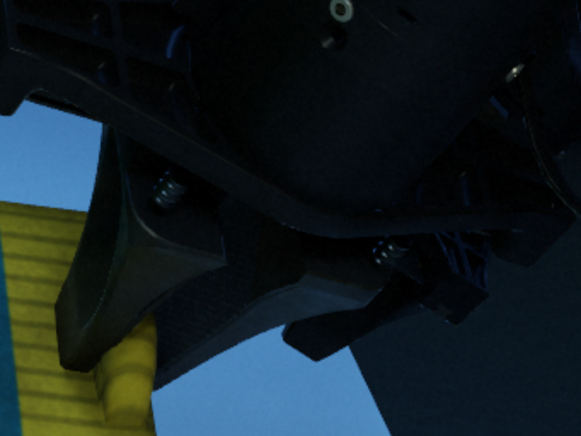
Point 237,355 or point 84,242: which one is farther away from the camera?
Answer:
point 237,355
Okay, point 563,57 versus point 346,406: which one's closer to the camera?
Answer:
point 563,57
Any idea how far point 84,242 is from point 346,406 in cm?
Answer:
~104 centimeters
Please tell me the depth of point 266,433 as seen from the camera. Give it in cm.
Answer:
~152 centimeters
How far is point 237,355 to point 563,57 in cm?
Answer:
~82 centimeters
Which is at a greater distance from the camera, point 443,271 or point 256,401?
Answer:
point 256,401
